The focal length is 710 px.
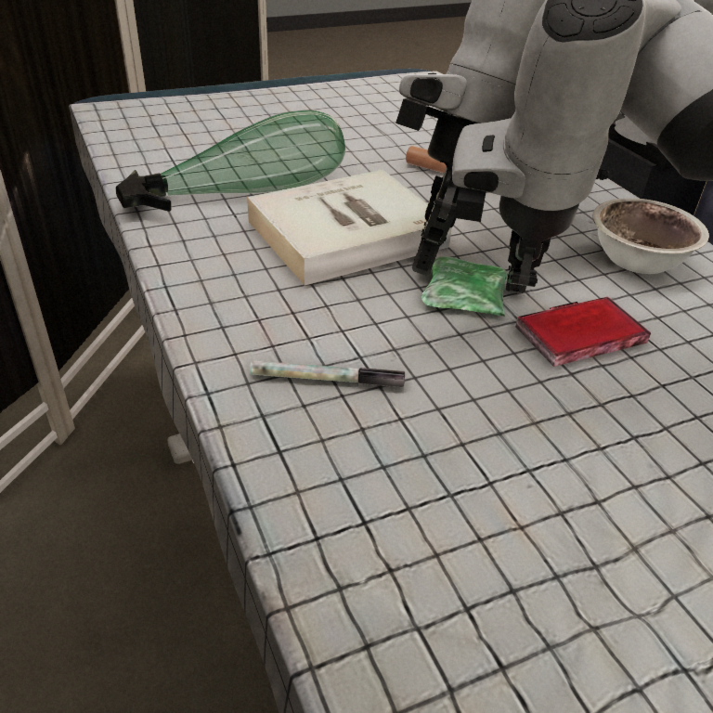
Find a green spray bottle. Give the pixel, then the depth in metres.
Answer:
(273, 168), 0.936 metres

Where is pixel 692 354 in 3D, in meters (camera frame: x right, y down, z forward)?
(0.352, -0.002, 0.746)

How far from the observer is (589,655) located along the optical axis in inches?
18.91

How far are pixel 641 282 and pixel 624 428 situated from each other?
10.52 inches

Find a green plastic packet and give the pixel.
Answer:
(473,295)

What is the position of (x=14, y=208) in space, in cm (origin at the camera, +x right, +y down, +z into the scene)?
(-62.6, -27.1, 130.2)

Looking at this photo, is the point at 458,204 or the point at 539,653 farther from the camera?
the point at 458,204

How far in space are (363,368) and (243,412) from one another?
12.1 centimetres

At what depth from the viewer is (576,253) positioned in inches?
35.33

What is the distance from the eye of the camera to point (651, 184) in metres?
1.150

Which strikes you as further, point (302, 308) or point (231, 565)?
point (302, 308)

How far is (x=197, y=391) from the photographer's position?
669mm

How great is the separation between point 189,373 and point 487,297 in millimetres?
332

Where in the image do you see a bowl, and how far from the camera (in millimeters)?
(634, 258), 831 millimeters

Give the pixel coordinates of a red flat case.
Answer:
[609, 333]

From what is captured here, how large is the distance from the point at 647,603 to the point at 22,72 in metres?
1.284

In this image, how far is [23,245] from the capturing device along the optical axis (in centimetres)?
134.6

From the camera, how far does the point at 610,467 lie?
61.5 cm

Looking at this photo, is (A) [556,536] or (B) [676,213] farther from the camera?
(B) [676,213]

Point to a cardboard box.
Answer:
[395,248]

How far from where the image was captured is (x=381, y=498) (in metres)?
0.578

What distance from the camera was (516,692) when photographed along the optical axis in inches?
18.07
